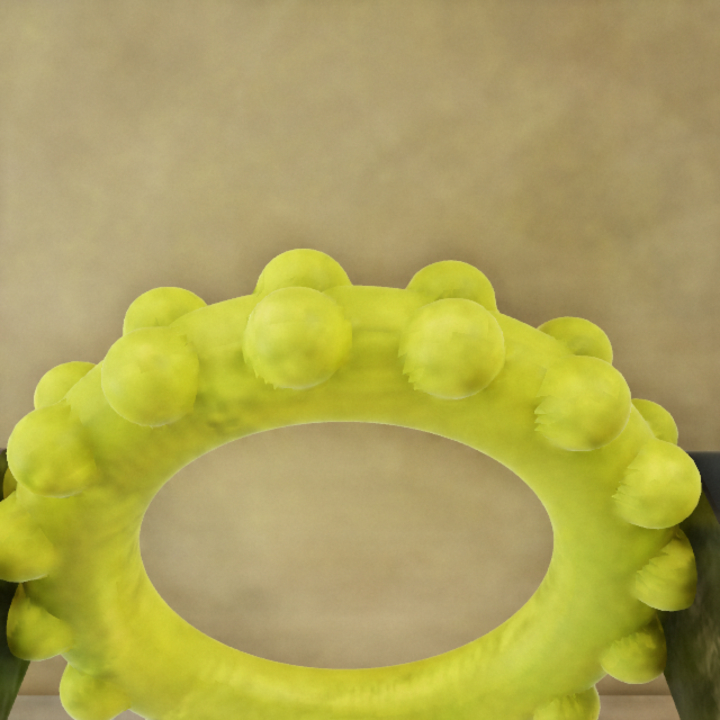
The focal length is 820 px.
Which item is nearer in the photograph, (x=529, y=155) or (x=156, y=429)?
(x=156, y=429)

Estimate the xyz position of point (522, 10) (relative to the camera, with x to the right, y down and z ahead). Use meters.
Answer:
(0.015, -0.032, 0.076)

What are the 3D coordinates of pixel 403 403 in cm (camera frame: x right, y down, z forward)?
(0.3, 0.3, 6.3)

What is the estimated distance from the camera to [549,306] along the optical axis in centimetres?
9.5

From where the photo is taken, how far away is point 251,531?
118 mm

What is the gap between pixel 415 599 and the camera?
0.13m

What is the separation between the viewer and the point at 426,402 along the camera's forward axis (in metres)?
0.06

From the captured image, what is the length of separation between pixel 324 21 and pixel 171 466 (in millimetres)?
43

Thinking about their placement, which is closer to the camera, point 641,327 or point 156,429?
point 156,429

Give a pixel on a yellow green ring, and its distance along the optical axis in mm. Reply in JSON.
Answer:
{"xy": [540, 408], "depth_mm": 63}

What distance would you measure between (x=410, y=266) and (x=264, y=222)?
1.7 cm

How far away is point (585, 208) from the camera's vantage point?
8.8cm

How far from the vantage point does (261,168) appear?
8.5cm

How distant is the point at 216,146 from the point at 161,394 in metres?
0.04

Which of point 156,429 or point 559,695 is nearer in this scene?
point 156,429

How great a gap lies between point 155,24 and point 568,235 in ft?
0.16

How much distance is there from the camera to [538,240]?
9.0cm

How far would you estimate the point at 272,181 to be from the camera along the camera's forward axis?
86 mm
